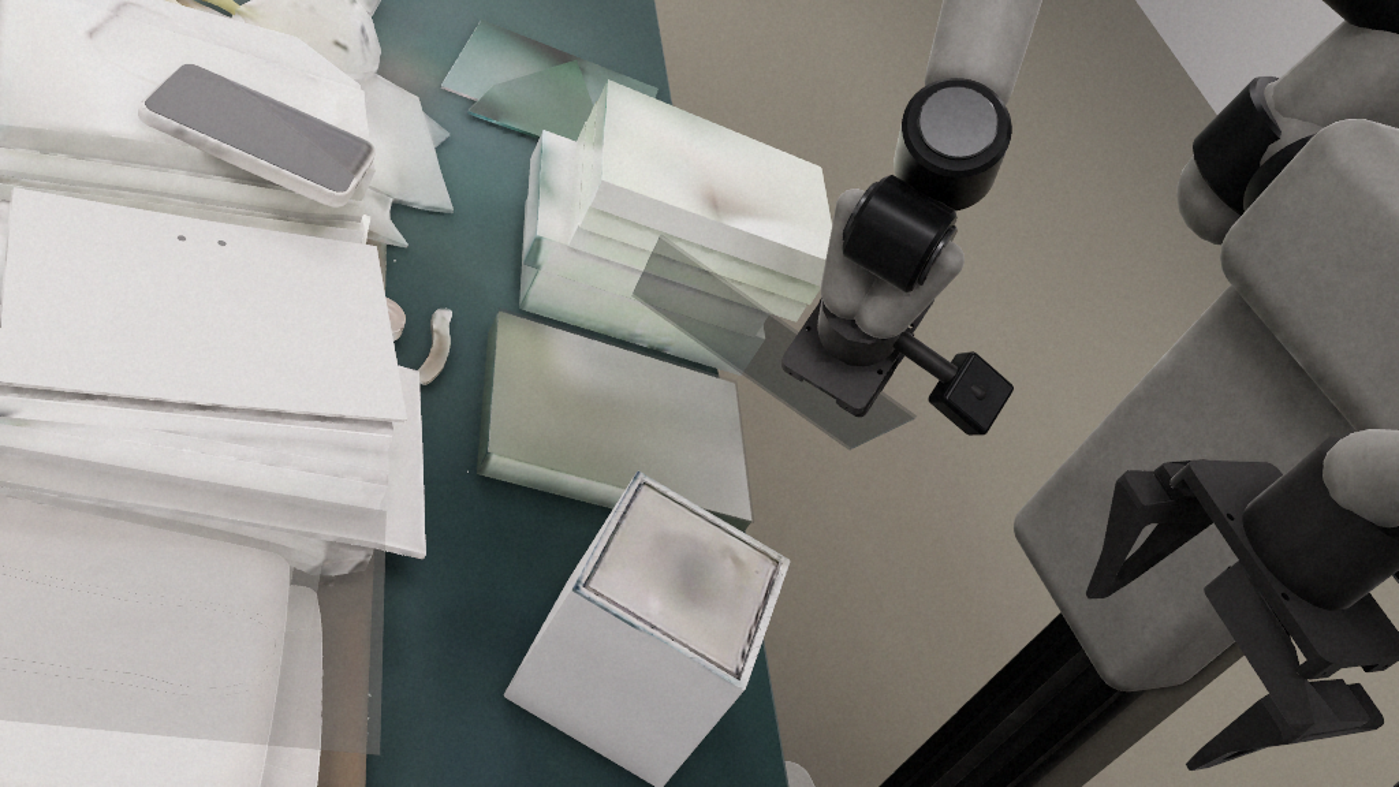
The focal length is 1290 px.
Which is farther away in this picture, the dark phone located at [325, 150] or the translucent sheet located at [476, 62]? Reply in plain English.
The translucent sheet is the more distant one.
How long is the dark phone located at [325, 150] at its longest point? Reply in plain English.
Around 154 mm, longest side.
